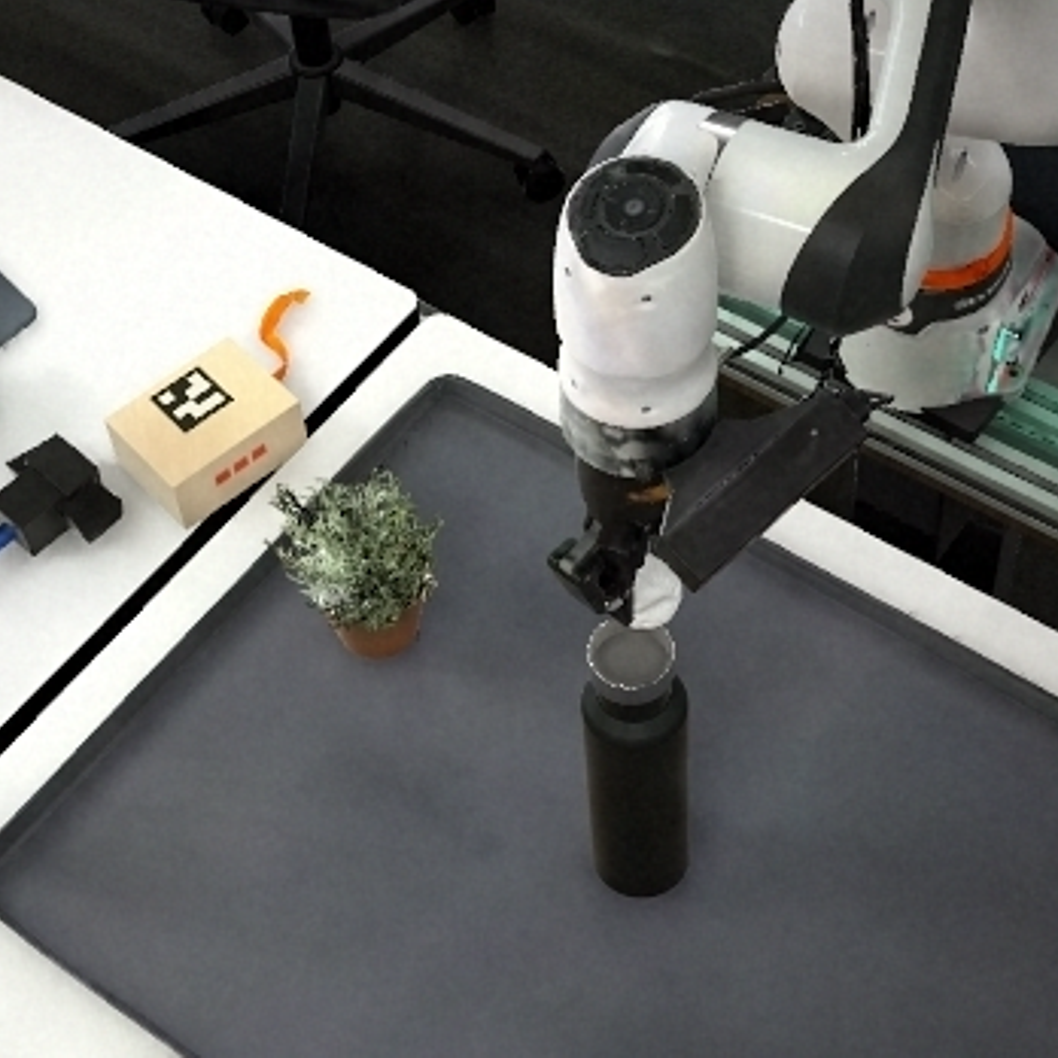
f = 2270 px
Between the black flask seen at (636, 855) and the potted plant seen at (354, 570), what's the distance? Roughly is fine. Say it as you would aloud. one foot
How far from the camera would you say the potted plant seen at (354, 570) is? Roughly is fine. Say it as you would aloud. six feet
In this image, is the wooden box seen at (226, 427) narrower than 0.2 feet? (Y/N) N
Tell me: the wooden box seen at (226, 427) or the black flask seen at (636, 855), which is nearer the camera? the black flask
